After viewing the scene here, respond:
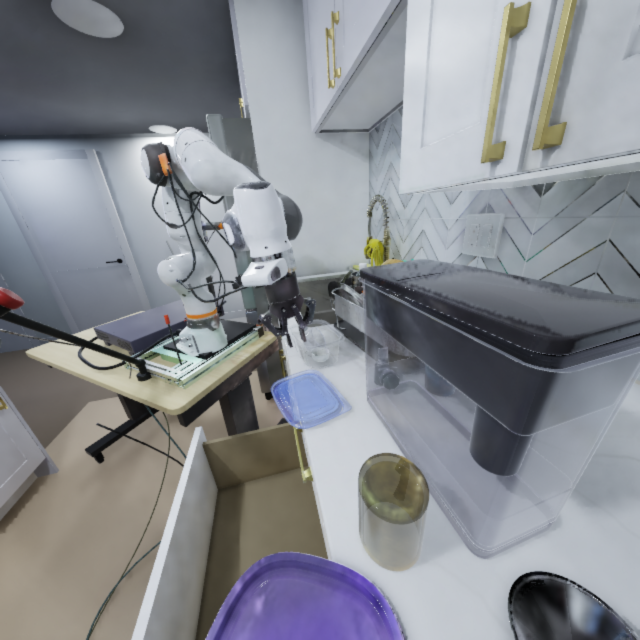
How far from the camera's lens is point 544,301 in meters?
0.200

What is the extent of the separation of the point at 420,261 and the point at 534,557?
0.372 meters

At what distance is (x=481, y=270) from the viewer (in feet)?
1.008

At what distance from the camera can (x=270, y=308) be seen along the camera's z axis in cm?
54.8

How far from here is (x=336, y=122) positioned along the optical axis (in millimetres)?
1194

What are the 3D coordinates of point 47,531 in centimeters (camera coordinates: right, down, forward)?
(-127.8, 99.2, 116.0)

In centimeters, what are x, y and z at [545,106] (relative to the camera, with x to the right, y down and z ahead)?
(23.9, -22.7, 26.3)

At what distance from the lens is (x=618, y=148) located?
231 mm

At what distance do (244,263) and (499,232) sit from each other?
4.100 ft

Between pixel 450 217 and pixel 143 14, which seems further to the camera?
pixel 143 14

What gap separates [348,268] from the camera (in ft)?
5.216

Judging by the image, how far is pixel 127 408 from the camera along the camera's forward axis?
1.573m

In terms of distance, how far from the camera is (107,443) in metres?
1.466

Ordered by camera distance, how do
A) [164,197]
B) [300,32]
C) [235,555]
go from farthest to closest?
[300,32] > [164,197] > [235,555]

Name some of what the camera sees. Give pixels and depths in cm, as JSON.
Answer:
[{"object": "metal dish rack", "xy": [356, 318], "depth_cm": 62.7}, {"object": "cabinet door", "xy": [467, 45], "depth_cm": 36.3}, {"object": "translucent cylindrical container", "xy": [395, 484], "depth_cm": 24.7}, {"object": "black dispenser lid", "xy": [568, 329], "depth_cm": 15.7}, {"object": "blue lid", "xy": [314, 407], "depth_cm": 46.4}, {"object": "clear container", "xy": [495, 423], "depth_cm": 19.7}]

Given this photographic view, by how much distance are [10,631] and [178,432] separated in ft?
2.863

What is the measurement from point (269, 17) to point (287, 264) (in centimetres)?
136.3

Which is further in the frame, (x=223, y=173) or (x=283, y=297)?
(x=223, y=173)
